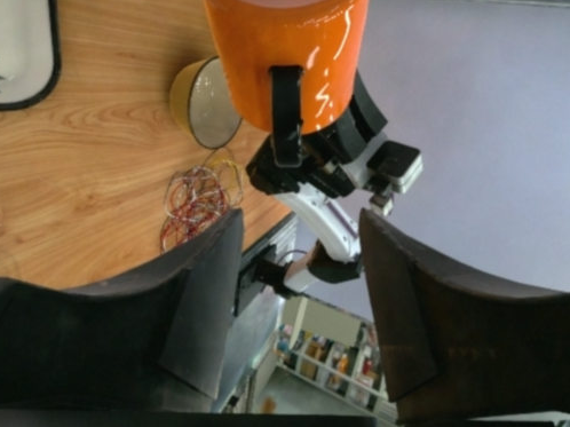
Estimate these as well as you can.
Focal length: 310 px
**Are my fingertips within 5 cm of the orange mug? True or false?**
false

